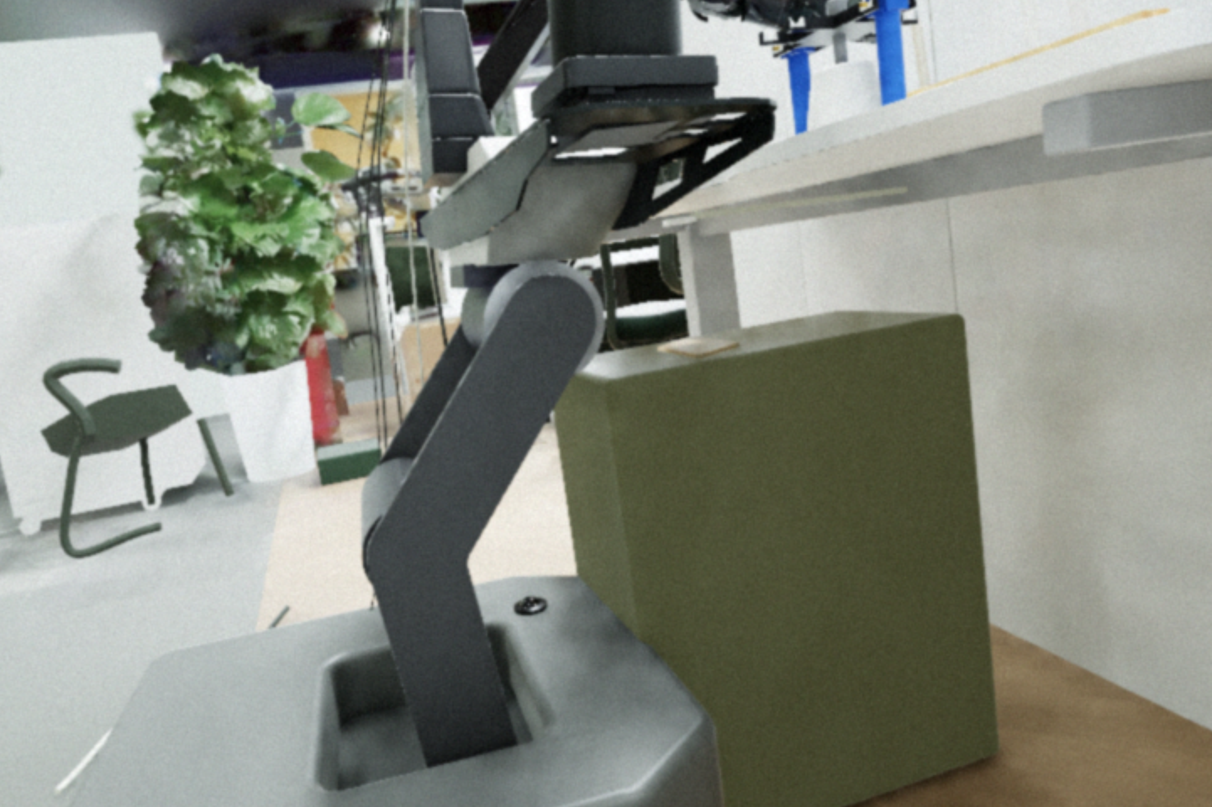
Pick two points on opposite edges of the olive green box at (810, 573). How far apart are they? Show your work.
True span ≈ 46.3 cm
Edge pixels: (605, 604), (983, 548)
Span in pixels = sqrt((983 - 605)^2 + (604 - 548)^2) = 382 px
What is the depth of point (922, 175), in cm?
88.6
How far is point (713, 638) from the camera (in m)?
0.90
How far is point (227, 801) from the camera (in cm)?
69.9
